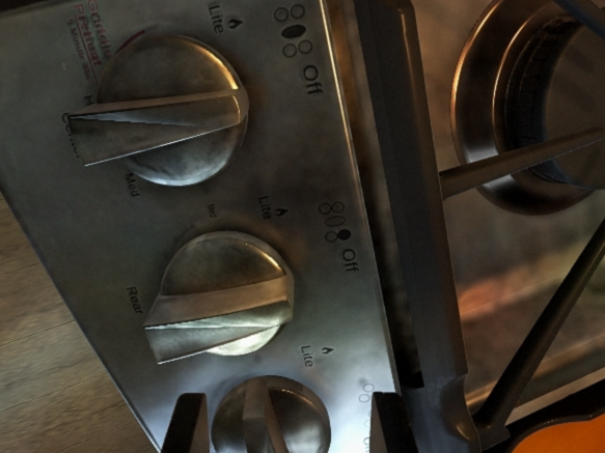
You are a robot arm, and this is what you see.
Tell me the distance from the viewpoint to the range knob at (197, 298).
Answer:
195 millimeters or so.
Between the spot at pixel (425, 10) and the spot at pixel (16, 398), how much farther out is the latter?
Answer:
The spot at pixel (16, 398) is 853 millimeters farther back.
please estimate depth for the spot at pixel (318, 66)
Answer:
The spot at pixel (318, 66) sits about 185 millimeters away.
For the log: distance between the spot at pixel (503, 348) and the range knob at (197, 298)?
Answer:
Around 188 millimeters.
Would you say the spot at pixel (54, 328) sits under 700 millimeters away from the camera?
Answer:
no
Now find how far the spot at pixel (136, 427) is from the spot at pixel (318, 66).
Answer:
Somewhere around 1225 millimeters.
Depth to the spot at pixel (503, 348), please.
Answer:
The camera is 299 millimeters from the spot at pixel (503, 348).
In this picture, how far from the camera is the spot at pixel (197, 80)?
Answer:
174 millimeters or so.
